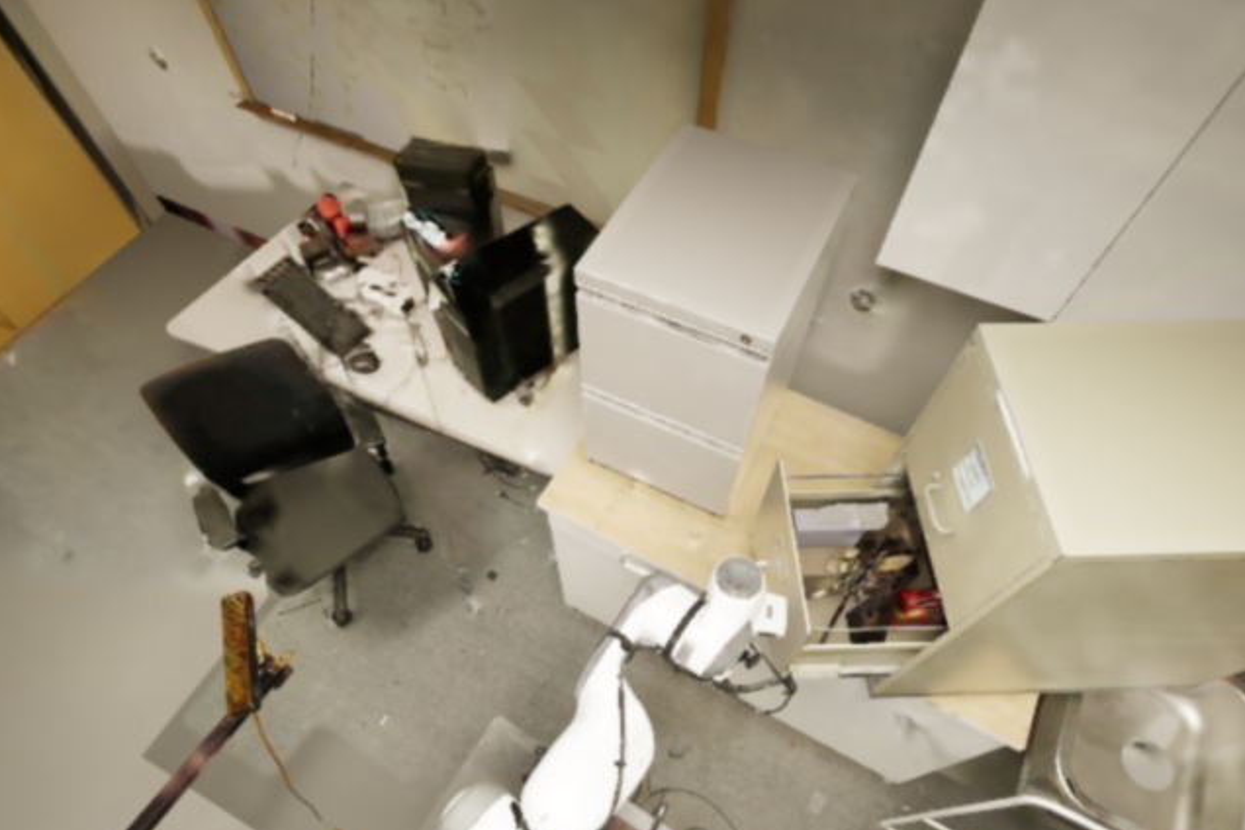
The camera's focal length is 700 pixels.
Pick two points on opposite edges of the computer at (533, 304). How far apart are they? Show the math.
True span ≈ 40.0 cm
Endpoints: (498, 239), (561, 357)
Span in pixels = √((561 - 498)² + (357 - 239)²) = 134 px
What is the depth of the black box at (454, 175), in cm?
193.8
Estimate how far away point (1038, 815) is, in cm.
224.1
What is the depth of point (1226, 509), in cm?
90.8
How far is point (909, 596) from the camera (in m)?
1.332
